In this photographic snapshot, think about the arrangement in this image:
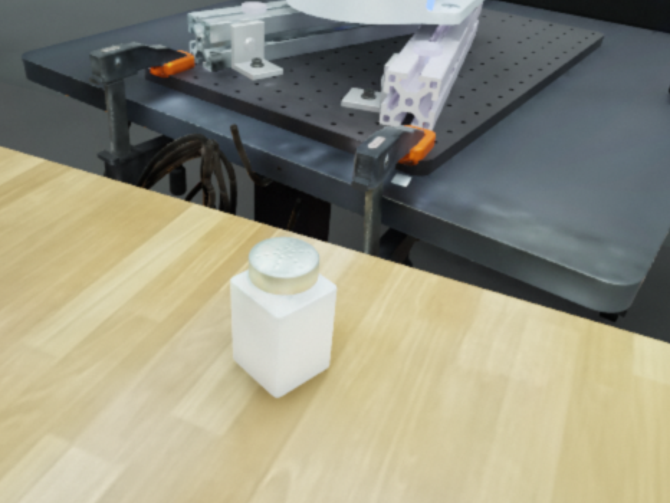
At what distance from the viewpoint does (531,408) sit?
0.288 metres

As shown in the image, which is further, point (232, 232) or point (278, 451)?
point (232, 232)

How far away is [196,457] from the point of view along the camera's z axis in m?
0.249

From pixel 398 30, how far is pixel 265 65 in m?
0.194

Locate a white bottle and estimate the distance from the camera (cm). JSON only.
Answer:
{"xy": [266, 328], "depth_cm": 26.0}

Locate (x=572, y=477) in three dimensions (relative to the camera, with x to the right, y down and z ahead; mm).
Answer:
(99, 95, 258)

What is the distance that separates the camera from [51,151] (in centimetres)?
207.9

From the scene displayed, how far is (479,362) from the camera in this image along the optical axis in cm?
31.1

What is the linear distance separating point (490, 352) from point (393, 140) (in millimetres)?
156

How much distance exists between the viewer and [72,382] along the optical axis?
27.7 centimetres

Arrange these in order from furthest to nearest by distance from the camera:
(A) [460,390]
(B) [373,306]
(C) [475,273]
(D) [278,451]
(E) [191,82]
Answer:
(C) [475,273] → (E) [191,82] → (B) [373,306] → (A) [460,390] → (D) [278,451]

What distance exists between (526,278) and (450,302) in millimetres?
71

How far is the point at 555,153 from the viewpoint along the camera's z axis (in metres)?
0.508

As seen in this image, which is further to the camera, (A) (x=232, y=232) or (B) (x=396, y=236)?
(B) (x=396, y=236)

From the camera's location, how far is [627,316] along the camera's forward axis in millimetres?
1553

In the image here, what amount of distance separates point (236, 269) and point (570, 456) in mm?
201

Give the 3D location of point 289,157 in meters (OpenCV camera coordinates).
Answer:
(-0.035, -0.071, 0.467)

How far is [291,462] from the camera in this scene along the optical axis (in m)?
0.252
